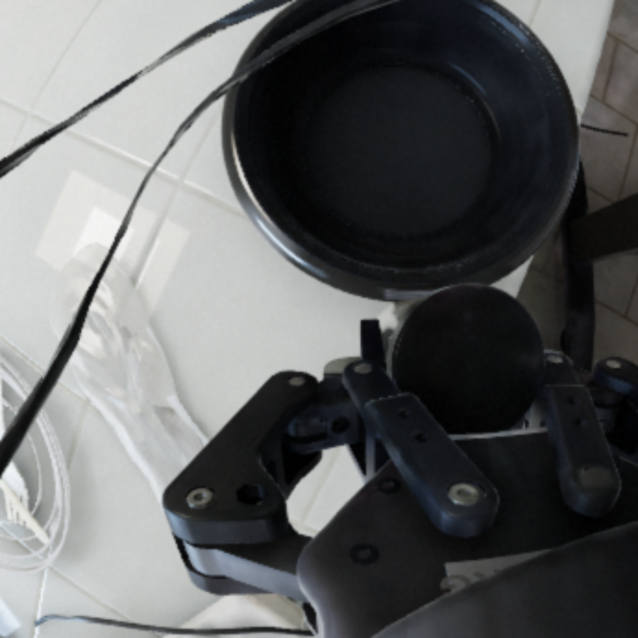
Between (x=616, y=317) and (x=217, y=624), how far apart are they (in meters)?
1.291

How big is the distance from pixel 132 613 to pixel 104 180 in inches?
12.13

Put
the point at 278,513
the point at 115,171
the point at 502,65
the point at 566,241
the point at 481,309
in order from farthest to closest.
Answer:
the point at 566,241 > the point at 115,171 > the point at 502,65 > the point at 481,309 > the point at 278,513

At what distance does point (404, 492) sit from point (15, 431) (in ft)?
0.242

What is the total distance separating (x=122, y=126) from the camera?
259 mm

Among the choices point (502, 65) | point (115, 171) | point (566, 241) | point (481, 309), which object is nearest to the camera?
point (481, 309)

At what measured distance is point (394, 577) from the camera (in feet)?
0.208

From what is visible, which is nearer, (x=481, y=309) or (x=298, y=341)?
(x=481, y=309)

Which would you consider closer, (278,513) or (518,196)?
(278,513)

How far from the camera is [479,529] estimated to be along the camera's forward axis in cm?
6.7

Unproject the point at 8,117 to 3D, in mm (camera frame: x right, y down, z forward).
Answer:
(-247, -148, 269)

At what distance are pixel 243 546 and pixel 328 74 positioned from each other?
9.91 inches

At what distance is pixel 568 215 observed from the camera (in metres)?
0.998

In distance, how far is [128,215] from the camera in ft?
0.330

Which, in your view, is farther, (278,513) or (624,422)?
(624,422)

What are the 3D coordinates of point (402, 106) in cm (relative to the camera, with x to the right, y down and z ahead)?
(4.8, -12.5, 24.1)

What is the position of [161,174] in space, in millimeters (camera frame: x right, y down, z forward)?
(-99, -87, 258)

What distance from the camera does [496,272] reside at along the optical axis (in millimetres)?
190

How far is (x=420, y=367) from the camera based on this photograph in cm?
11.5

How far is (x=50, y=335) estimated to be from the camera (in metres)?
0.267

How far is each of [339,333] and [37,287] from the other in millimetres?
207

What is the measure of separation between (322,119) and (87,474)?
0.902 ft

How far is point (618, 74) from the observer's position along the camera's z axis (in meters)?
1.081
